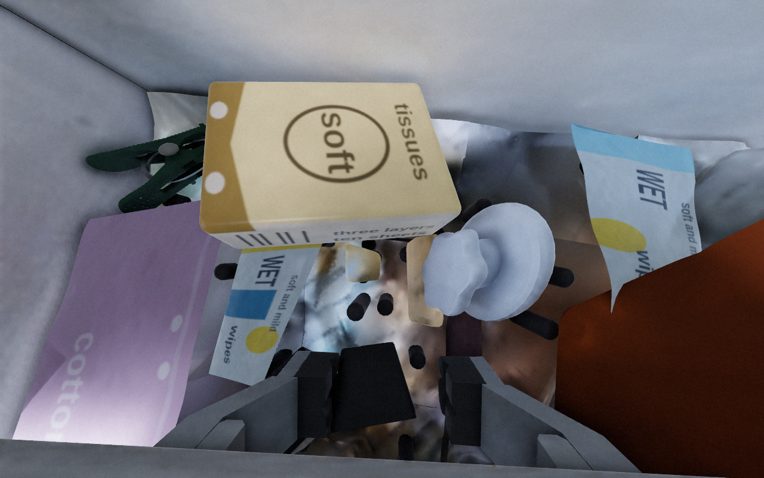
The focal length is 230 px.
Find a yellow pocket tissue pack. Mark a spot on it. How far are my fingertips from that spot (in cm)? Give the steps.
Where the fingertips would meet: at (388, 371), depth ≈ 8.3 cm
Yellow pocket tissue pack: at (274, 195), depth ≈ 6.3 cm
Ahead = object depth - fingertip depth = 6.3 - 8.3 = -2.0 cm
Right of the fingertips ≈ -3.2 cm
Down from the fingertips ≈ -6.0 cm
Straight-line distance = √(ahead² + right² + down²) = √((-2.0)² + (-3.2)² + (-6.0)²) = 7.1 cm
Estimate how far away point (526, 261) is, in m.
0.06
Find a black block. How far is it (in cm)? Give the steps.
Location: (377, 397)
Opposite edges: (335, 391), (405, 379)
Size in the image = √((405 - 335)² + (391 - 379)²) = 71 px
Actual size ≈ 2.3 cm
Depth = focal length · actual size / size in the image = 230 · 2.3 / 71 = 7.5 cm
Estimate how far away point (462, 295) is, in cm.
6.3
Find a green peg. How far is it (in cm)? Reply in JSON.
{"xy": [190, 171], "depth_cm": 9.5}
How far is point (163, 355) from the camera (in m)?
0.08
